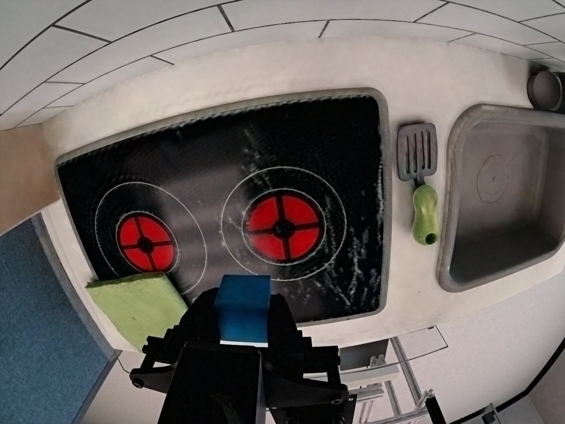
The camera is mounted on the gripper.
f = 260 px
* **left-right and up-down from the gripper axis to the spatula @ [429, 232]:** 5.1 in to the right; 1.3 in up
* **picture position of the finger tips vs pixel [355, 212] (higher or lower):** lower
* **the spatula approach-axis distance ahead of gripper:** 1.1 in
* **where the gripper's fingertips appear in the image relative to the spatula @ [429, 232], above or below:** below
